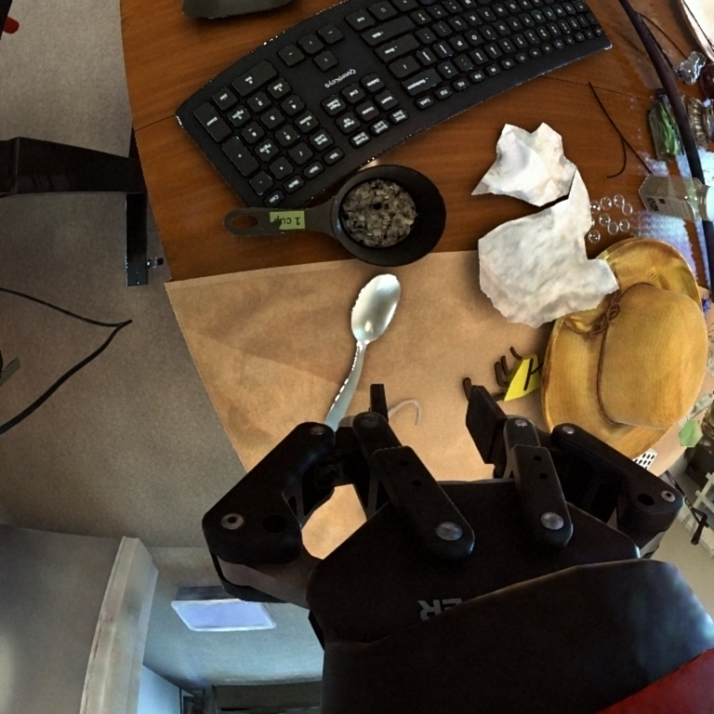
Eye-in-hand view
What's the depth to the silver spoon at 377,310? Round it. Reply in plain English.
The camera sees the silver spoon at 377,310 at a depth of 33 centimetres.
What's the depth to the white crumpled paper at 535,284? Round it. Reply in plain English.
The camera sees the white crumpled paper at 535,284 at a depth of 30 centimetres.
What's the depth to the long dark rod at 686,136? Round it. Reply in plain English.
The camera sees the long dark rod at 686,136 at a depth of 26 centimetres.
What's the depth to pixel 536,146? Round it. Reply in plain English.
The camera sees pixel 536,146 at a depth of 26 centimetres.
